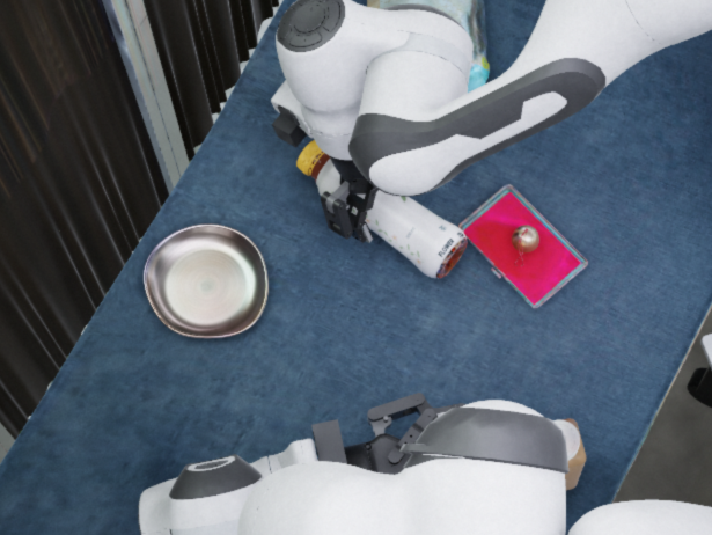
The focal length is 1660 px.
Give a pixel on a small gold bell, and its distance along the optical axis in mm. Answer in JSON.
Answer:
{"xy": [526, 240], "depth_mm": 1815}

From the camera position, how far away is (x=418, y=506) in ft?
3.88

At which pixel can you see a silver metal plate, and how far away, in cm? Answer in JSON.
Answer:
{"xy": [183, 276], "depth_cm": 184.0}

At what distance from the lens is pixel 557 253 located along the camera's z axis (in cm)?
183.1

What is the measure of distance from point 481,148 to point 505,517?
0.43 meters

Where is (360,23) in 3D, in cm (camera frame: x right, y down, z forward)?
(0.4, -22.3, 152.1)

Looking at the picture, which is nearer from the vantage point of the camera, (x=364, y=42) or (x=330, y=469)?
(x=330, y=469)

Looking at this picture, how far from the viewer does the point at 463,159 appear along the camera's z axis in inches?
58.59

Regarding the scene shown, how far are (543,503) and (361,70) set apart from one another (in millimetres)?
539

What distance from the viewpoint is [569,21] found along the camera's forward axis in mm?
1388

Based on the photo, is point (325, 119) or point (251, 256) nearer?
point (325, 119)

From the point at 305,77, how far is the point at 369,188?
0.716 feet

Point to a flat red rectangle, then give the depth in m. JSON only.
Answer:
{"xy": [492, 241], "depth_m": 1.838}

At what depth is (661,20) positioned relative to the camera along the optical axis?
1358 mm

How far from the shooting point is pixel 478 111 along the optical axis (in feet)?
4.71

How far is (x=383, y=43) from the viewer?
1.52 m

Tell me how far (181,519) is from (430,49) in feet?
1.58

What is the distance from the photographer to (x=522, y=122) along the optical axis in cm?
144.0

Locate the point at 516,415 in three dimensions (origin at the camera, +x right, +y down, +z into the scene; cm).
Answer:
(11.4, 10.5, 117.7)

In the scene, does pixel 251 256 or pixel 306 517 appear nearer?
pixel 306 517
